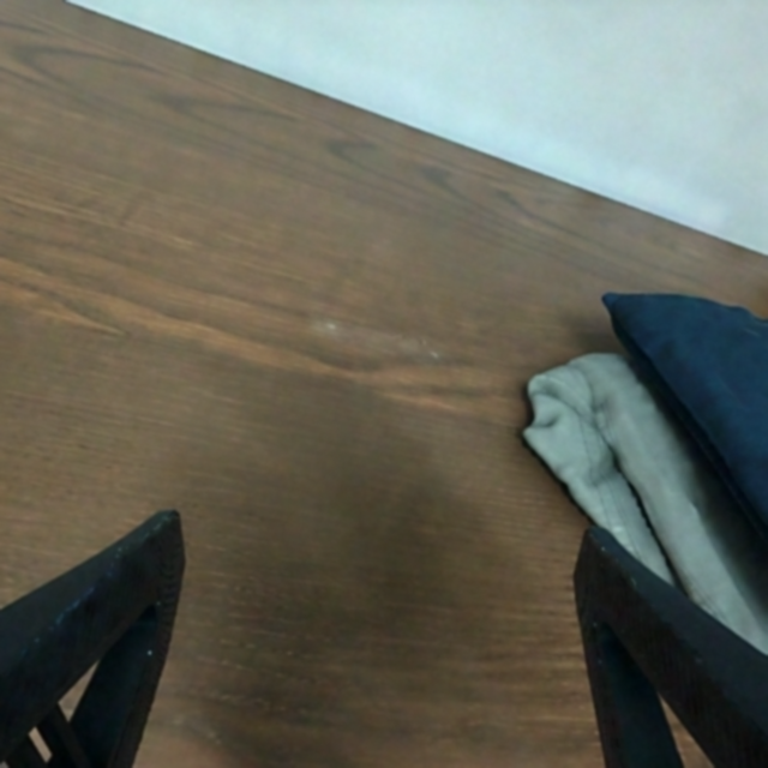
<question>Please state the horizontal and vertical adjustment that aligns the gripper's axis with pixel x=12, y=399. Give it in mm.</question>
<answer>left: 175 and down: 49</answer>
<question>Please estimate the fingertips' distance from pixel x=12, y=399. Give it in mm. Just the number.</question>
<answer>221</answer>
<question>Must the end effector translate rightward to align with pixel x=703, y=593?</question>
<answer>yes</answer>
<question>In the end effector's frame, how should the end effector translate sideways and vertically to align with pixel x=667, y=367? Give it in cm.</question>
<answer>right: 14.6 and down: 5.7</answer>
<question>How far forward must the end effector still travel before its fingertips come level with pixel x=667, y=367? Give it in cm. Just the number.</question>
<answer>18.7</answer>
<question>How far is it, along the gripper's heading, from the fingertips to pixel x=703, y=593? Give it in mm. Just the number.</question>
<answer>109</answer>
